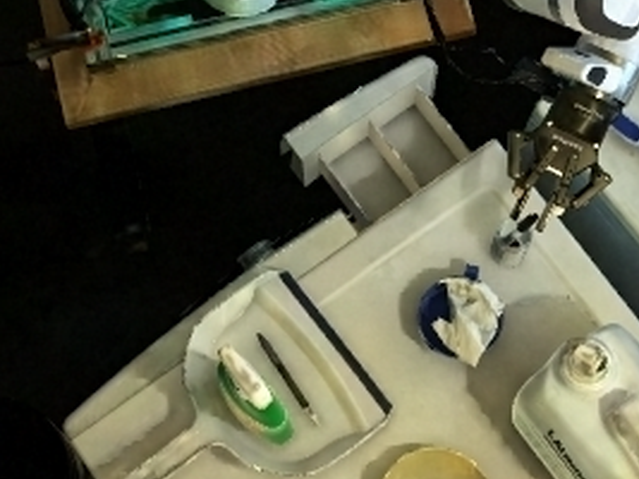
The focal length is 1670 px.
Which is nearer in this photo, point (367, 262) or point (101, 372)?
point (367, 262)

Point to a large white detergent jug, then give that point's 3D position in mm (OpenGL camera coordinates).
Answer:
(594,420), at (315, -207, -1939)

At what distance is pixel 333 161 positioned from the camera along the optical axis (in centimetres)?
233.4

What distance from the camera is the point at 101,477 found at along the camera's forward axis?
212.0 centimetres

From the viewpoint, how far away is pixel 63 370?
3190 millimetres

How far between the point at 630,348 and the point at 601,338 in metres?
0.041

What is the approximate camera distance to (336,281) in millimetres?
2172

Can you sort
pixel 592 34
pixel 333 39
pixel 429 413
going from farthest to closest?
pixel 333 39, pixel 429 413, pixel 592 34

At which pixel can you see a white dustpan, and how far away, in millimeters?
[357,398], 2127 millimeters

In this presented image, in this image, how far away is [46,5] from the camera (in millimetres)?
2446

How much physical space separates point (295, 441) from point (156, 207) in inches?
47.67

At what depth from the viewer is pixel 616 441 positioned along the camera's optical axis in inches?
75.94

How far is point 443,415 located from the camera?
213.4 cm

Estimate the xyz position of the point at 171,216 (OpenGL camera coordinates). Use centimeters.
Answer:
(-29.0, 4.4, -325.3)

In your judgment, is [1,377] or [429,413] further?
[1,377]

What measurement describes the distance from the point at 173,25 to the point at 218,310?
488 millimetres

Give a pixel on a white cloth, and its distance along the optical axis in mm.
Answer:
[467,329], 2077 mm

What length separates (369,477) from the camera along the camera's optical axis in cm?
211.8

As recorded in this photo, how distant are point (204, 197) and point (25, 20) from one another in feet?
1.724

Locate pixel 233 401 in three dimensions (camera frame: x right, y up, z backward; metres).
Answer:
(-0.104, -0.195, -2.015)
